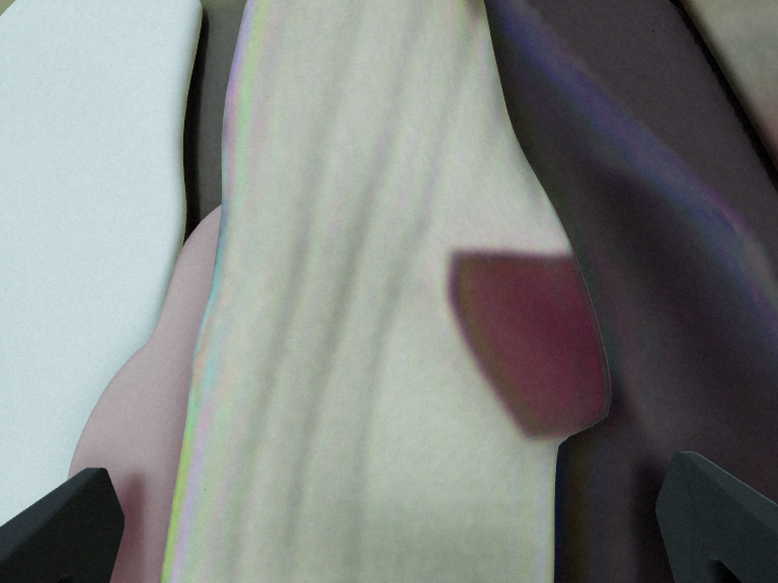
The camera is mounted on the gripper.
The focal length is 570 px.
left/right + up/down from the gripper axis to point [177, 91]
Report lengths in centimetres.
You'd go 4.2 centimetres left and 5.0 centimetres up.
left/right + up/down from the gripper axis to point [748, 90]
Report lengths in centimetres.
You'd go 6.4 centimetres right and 5.3 centimetres up.
left/right + up/down from the gripper axis to point [629, 317]
Report lengths in centimetres.
You'd go 4.5 centimetres right and 1.5 centimetres up.
How deep is point [748, 90] relative to the fingertips, in the gripper's pointing direction? Report lengths in centimetres.
4.3 centimetres more.
